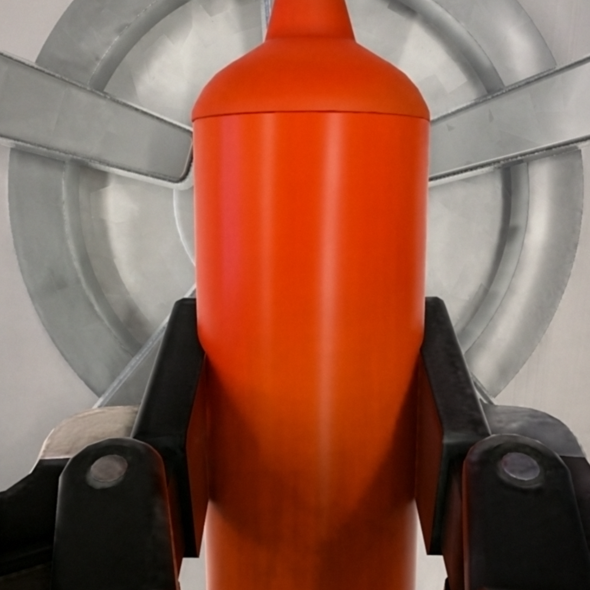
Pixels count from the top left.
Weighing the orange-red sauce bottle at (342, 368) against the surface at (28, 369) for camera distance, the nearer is the orange-red sauce bottle at (342, 368).
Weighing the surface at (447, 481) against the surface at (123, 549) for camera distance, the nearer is the surface at (123, 549).
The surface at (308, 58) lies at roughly 10 cm from the camera.
